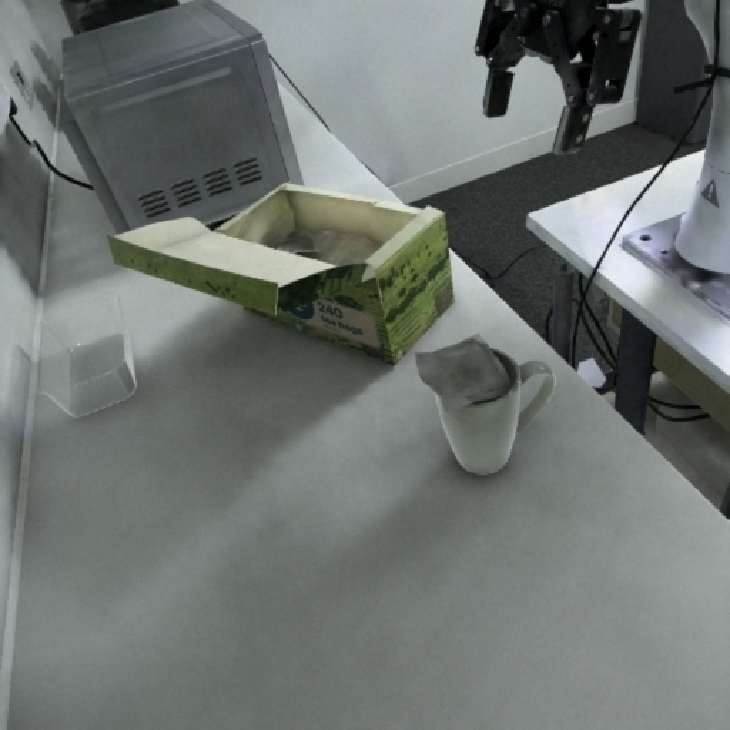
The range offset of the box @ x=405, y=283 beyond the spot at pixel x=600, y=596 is nineteen centimetres.
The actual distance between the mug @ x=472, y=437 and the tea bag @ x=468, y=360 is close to six centimetres.
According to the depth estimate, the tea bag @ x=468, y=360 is forty-nine centimetres from the camera.
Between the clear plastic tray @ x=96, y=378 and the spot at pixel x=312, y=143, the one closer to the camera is the clear plastic tray @ x=96, y=378.
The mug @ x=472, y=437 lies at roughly forty-nine centimetres from the camera.
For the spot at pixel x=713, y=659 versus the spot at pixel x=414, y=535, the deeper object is the spot at pixel x=414, y=535.
